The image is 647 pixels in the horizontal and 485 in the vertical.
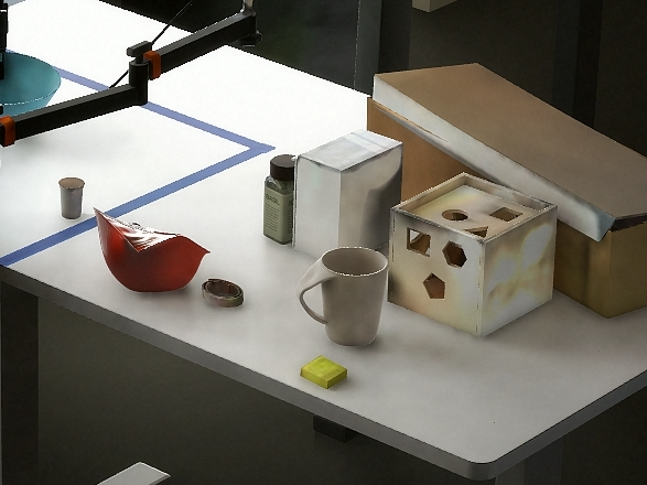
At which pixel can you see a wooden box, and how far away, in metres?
(445,286), 4.055 metres

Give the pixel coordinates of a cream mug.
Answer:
[341, 268]

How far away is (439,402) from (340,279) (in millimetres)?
199

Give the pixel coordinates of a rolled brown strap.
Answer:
(214, 299)

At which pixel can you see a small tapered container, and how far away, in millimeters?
(71, 185), 4298 millimeters

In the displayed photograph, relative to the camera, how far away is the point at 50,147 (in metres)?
4.524

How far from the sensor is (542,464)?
13.822 ft

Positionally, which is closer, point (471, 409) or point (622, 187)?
point (471, 409)

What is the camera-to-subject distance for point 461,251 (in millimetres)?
4217

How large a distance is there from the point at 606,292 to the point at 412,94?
1.427 ft

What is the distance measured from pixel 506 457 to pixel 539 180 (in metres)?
0.490

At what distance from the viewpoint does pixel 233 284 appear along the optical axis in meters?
4.127

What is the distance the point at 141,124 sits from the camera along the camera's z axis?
4606mm

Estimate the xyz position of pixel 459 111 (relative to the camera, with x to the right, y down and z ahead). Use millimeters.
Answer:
(177, -171, 4323)

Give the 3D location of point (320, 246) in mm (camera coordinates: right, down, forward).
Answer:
(-4, 5, 4221)

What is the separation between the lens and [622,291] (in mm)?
4103

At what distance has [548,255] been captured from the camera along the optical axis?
4.112 metres

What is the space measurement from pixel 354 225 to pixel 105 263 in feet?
1.052

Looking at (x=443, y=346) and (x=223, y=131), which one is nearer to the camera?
(x=443, y=346)

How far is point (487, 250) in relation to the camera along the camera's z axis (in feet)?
13.116
